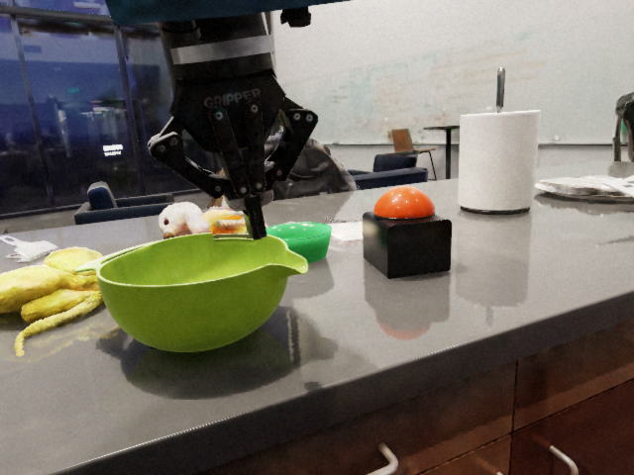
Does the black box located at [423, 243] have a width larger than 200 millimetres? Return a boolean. false
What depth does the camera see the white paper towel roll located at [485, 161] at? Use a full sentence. The white paper towel roll located at [485, 161] is at a depth of 918 millimetres.
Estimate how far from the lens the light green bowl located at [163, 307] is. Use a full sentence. The photo places the light green bowl located at [163, 307] at a depth of 351 millimetres.
